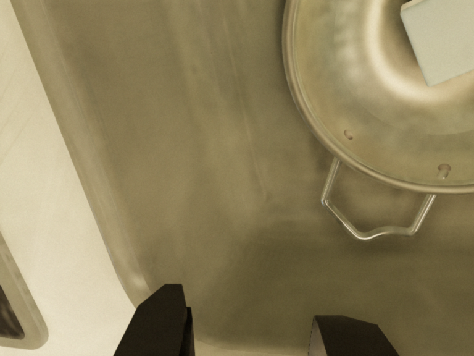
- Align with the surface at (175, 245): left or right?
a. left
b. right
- a
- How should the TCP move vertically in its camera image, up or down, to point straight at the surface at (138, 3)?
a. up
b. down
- a
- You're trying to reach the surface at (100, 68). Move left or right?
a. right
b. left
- b
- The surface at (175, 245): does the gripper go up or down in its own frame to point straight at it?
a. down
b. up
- a
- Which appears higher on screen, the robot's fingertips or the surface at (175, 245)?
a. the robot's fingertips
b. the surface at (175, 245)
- b
